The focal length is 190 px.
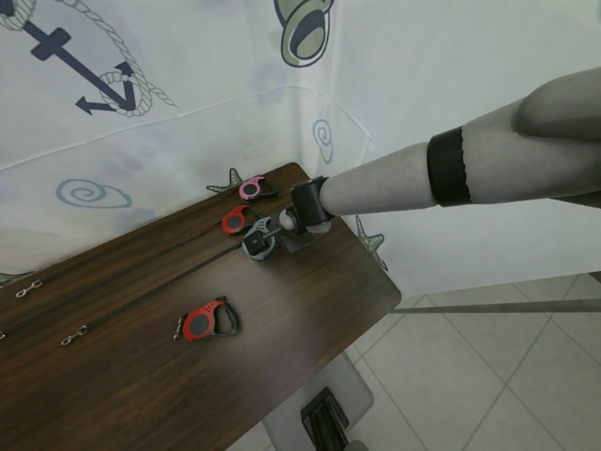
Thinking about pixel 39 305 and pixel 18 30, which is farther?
pixel 39 305

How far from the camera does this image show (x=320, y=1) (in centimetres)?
35.2

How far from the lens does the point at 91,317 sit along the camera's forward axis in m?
0.470

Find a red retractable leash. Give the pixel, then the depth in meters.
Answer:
[206,324], 0.452 meters

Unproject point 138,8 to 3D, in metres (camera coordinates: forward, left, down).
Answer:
(0.282, 0.244, -0.326)

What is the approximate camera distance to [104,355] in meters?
0.440

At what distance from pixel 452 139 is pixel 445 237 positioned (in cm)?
27.4

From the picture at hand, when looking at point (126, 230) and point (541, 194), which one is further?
point (126, 230)

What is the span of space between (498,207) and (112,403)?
2.649 ft

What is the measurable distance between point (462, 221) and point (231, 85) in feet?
1.760

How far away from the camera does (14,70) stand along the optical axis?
0.893 ft

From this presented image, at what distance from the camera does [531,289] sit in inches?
53.05

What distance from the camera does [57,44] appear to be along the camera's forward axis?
276 mm

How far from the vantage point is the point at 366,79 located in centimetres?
35.9

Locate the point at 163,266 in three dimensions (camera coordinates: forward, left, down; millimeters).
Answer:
(534, 391, 117)

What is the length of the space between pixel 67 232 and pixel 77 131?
0.984ft

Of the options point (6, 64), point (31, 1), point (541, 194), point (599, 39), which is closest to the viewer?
point (541, 194)

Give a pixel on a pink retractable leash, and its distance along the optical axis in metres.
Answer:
(251, 193), 0.619 metres

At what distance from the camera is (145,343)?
0.455 meters
